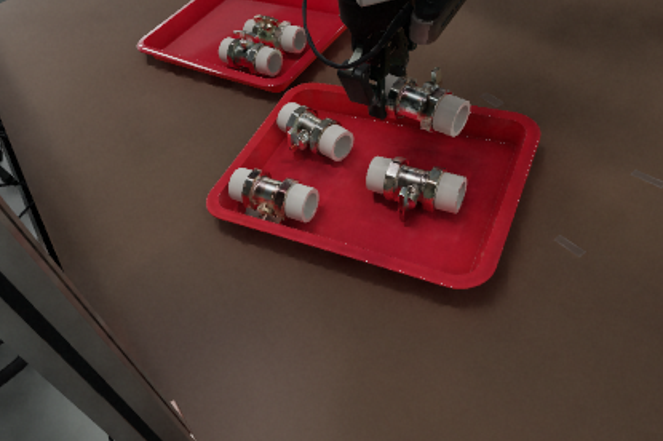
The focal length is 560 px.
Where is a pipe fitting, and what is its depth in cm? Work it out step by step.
Position in the image: (250, 56)
Endpoints: (222, 43), (282, 63)
Apparent size = √((282 − 222)² + (63 − 43)²) = 63 px
True size ≈ 10.4 cm
Depth = focal length × true size / apparent size = 560 × 10.4 / 63 = 92.4 cm
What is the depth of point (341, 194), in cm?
66.8
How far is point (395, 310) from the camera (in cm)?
54.9
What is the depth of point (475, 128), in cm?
68.1
